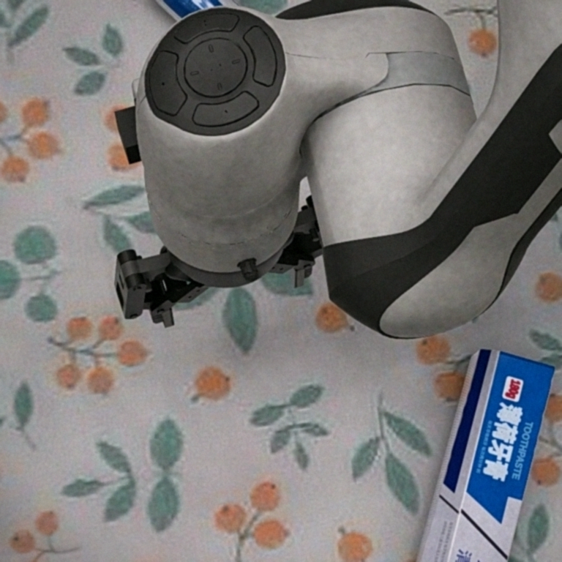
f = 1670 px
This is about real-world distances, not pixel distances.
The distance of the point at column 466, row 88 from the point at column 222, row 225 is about 5.9 inches.
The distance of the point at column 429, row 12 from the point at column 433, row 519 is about 16.0 inches.
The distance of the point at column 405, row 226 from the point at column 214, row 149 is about 4.0 inches.
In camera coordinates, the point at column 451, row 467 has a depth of 45.4 inches.
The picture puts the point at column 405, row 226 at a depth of 32.1 inches.
